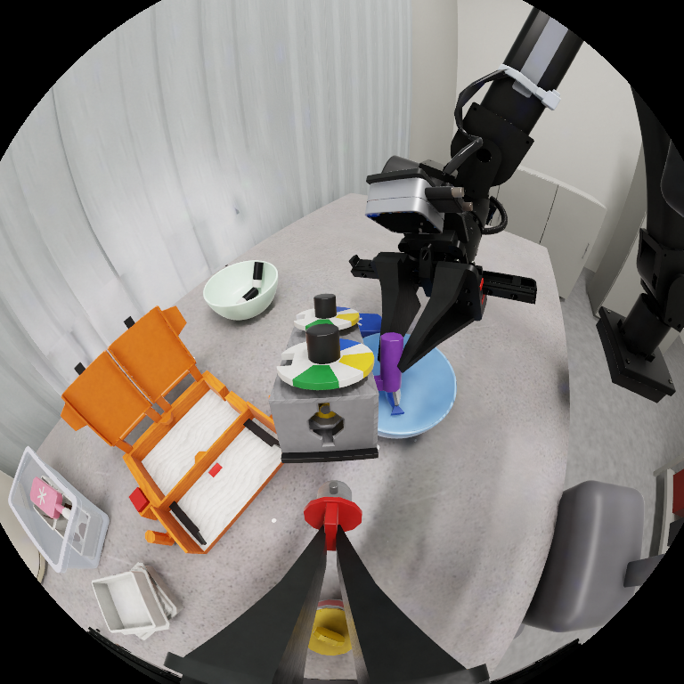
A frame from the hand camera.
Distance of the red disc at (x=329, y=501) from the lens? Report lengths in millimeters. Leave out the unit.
97
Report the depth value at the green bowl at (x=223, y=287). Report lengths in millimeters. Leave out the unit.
437
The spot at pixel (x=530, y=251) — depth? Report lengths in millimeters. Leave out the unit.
585
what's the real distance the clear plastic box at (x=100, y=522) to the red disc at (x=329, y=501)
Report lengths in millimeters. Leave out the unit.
321
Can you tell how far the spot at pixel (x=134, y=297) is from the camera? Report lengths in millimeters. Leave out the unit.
391
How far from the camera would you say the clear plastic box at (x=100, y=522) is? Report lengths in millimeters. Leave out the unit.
166
